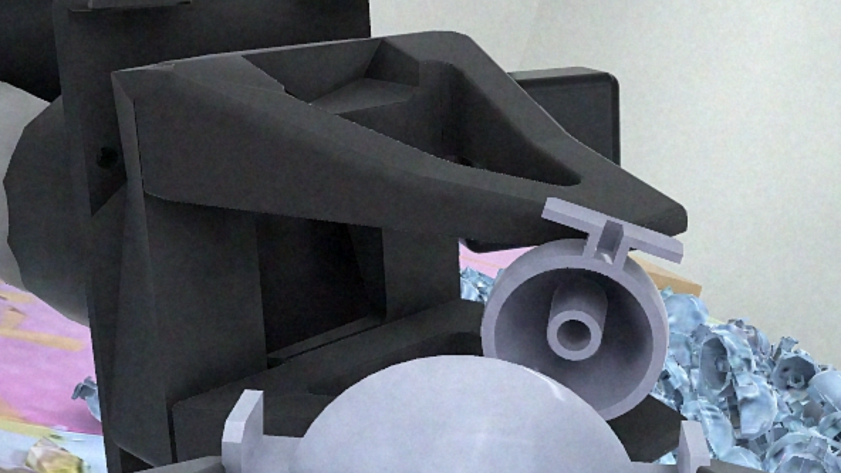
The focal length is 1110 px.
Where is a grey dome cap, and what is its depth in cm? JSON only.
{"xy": [541, 318], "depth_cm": 15.5}
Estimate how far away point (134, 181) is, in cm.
18.2
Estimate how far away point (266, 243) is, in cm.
21.9
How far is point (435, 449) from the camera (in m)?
0.07
